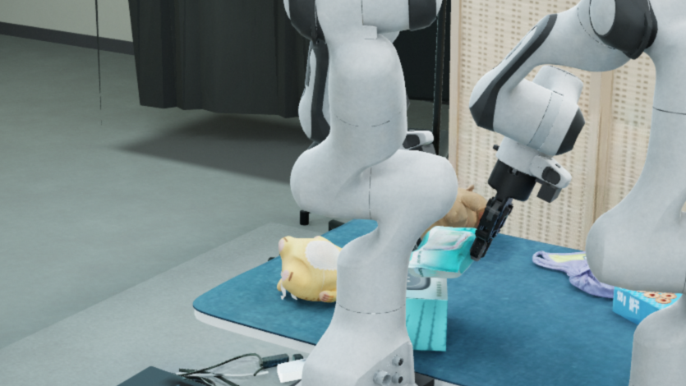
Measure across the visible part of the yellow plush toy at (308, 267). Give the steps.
Real size ≈ 11.6 cm
Edges: (307, 300), (310, 238)
Size in pixels = √((310 − 307)² + (300 − 238)²) = 62 px
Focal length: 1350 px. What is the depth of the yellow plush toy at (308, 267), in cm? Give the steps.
Depth = focal length × real size / size in pixels = 1350 × 11.6 / 62 = 252.6 cm
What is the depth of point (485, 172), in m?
3.673
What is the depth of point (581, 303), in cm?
253.4
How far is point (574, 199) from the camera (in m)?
3.457
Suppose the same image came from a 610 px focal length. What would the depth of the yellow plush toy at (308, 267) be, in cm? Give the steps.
Depth = focal length × real size / size in pixels = 610 × 11.6 / 62 = 114.1 cm
